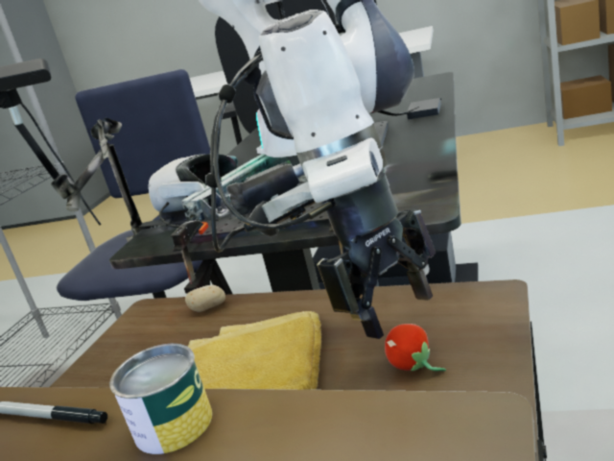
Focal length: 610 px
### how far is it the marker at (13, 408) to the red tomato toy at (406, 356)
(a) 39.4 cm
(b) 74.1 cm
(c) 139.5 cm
(a) 39.4 cm

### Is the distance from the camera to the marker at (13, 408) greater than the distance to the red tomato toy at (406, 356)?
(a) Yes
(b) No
(b) No

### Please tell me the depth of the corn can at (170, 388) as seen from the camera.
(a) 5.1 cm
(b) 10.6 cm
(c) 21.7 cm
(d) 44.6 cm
(d) 44.6 cm

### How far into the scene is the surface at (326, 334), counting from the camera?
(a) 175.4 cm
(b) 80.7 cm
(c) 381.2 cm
(b) 80.7 cm

